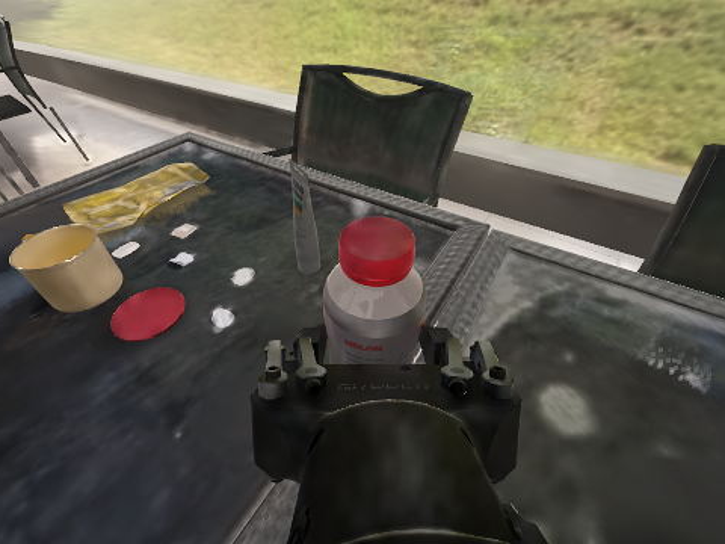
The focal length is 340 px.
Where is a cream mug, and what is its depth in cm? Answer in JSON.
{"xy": [62, 266], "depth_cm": 40.3}
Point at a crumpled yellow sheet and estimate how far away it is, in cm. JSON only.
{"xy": [151, 188], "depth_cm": 66.7}
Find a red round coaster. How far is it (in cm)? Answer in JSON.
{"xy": [129, 322], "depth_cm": 43.5}
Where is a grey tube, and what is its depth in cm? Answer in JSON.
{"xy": [302, 253], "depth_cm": 47.4}
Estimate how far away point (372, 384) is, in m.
0.124
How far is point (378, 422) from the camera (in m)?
0.080
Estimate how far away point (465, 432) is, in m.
0.092
